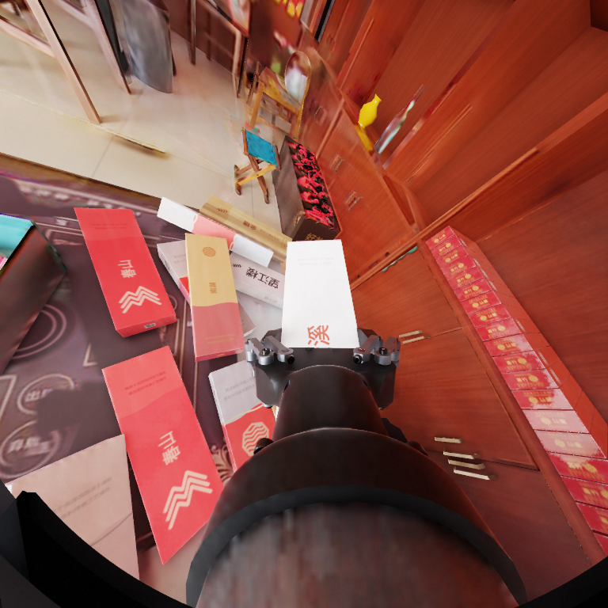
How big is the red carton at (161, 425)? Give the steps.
Actual span ≈ 28.1 cm
Edge pixels: (140, 355), (195, 532)
Apparent span = √((195 − 140)² + (532 − 355)²) = 185 px
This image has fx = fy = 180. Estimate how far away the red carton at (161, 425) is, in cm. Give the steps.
Distance from the camera = focal length × actual span ÷ apparent span = 180 × 28.1 ÷ 185 = 27.3 cm
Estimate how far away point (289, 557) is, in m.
0.027
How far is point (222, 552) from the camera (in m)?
0.034
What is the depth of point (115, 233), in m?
0.379
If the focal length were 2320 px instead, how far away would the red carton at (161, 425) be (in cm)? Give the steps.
Distance from the camera = focal length × actual span ÷ apparent span = 2320 × 28.1 ÷ 185 = 352.4 cm
